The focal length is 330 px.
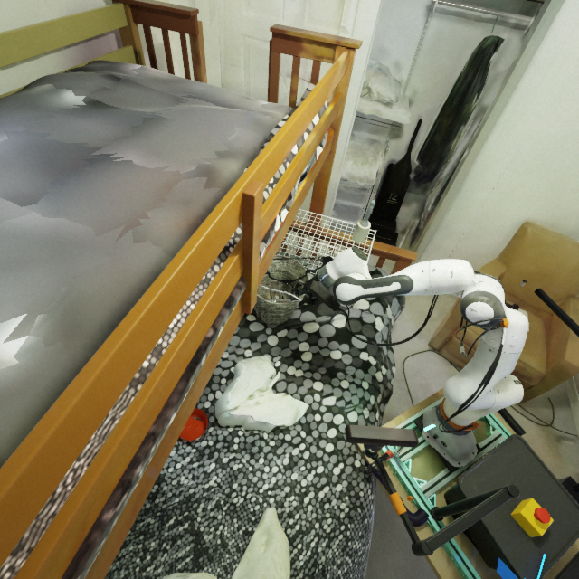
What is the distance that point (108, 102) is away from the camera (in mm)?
1070

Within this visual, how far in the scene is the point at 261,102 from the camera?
1.214 metres

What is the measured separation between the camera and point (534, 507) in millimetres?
1011

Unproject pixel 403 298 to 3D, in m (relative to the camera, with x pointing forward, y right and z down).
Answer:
(2.061, 0.699, 0.059)

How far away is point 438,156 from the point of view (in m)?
2.593

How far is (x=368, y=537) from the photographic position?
1.241m

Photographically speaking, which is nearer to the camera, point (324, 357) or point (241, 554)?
point (241, 554)

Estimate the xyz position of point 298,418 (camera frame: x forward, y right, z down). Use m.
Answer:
(1.350, 0.038, 0.520)

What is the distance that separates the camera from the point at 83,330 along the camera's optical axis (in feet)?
1.812

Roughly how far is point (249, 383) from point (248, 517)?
45.2cm

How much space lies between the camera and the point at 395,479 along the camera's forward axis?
4.113ft

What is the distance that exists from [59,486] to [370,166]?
2.679 metres

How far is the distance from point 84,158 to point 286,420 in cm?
109.2

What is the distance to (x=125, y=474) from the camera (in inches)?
19.88

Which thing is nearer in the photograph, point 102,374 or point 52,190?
point 102,374

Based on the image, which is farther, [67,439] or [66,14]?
[66,14]

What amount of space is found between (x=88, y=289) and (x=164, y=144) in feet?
1.741
